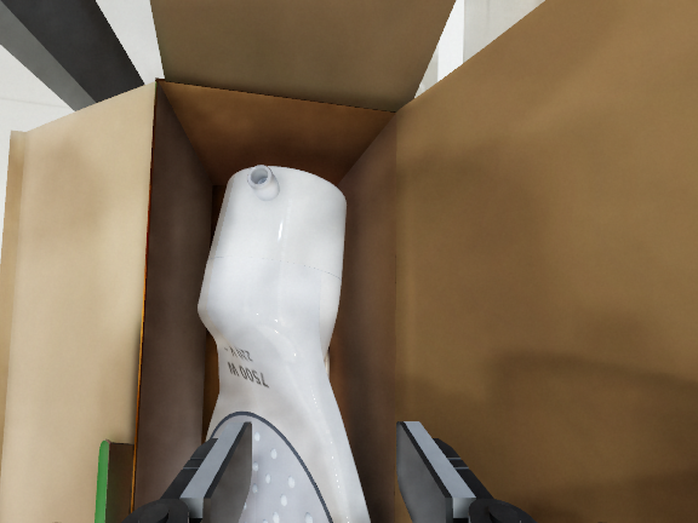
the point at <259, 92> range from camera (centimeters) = 14
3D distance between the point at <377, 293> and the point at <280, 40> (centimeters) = 13
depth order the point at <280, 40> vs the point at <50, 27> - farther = point at <50, 27>
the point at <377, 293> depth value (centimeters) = 18
